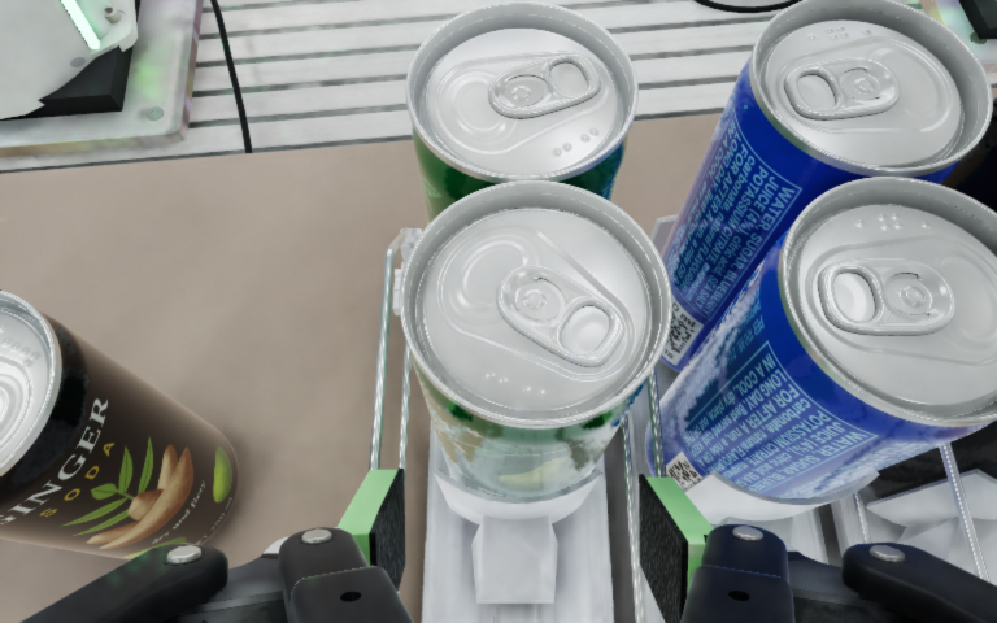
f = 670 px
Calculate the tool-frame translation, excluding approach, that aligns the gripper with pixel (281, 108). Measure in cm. 16.9 centimetres to the left; 17.8 centimetres up.
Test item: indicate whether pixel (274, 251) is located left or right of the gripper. Left.
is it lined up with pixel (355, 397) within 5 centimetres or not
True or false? False.
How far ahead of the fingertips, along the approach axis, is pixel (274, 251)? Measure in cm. 14.5 centimetres.
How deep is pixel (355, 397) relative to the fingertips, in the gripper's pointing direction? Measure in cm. 11.3 centimetres.
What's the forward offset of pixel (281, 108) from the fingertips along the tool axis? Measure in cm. 36.2 centimetres.
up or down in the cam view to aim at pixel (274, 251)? Up.
